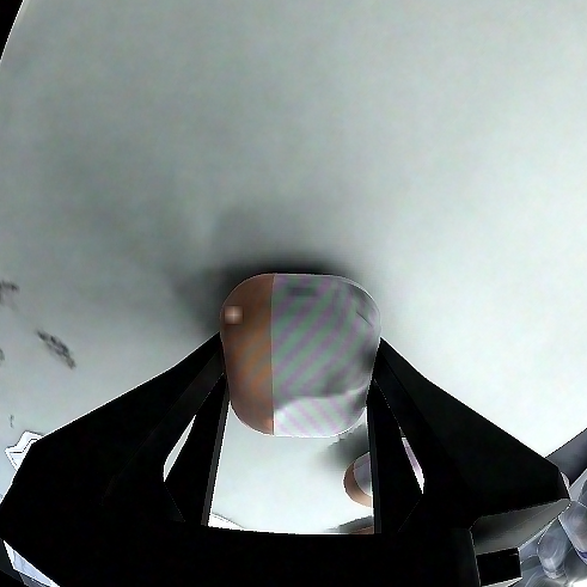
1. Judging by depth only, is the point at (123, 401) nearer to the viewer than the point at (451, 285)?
Yes.
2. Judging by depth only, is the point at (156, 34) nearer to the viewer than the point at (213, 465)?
Yes.
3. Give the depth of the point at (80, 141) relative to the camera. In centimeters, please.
8.7
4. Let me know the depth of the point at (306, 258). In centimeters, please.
10.6
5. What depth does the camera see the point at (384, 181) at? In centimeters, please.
9.2
